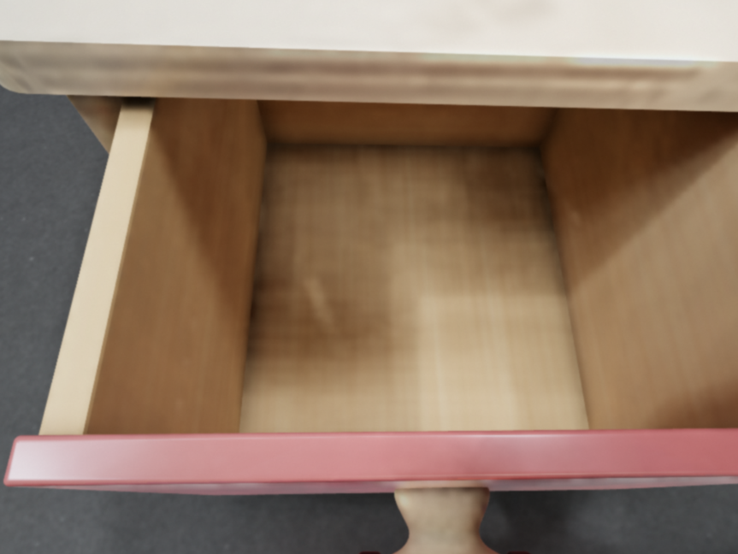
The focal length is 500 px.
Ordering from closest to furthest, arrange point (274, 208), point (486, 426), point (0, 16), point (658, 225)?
1. point (0, 16)
2. point (658, 225)
3. point (486, 426)
4. point (274, 208)

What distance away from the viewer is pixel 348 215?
17.1cm

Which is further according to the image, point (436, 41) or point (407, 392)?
point (407, 392)

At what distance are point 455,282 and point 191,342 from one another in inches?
3.49

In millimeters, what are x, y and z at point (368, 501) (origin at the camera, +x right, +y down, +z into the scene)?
(0, 67, 146)

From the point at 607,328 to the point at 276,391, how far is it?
0.09 m

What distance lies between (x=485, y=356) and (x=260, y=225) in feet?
0.28

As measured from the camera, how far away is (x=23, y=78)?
76 millimetres

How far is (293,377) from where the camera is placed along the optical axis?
14.7 cm

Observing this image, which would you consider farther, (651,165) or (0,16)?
(651,165)

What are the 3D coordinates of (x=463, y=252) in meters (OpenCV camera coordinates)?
(0.032, -0.008, 0.166)

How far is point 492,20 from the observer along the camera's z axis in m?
0.07

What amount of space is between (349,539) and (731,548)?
0.11 m

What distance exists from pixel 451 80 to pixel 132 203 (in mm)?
51

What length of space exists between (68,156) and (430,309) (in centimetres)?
15.3

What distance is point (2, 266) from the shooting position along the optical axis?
0.579 feet

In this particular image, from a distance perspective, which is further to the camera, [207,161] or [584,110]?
[584,110]

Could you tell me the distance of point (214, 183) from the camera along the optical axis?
0.12 meters

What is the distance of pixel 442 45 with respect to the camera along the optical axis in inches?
2.82

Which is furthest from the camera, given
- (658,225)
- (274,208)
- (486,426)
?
(274,208)

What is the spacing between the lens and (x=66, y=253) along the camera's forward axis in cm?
17.9

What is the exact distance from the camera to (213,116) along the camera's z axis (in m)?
0.12

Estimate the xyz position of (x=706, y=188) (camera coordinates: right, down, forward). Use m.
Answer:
(0.065, -0.017, 0.096)
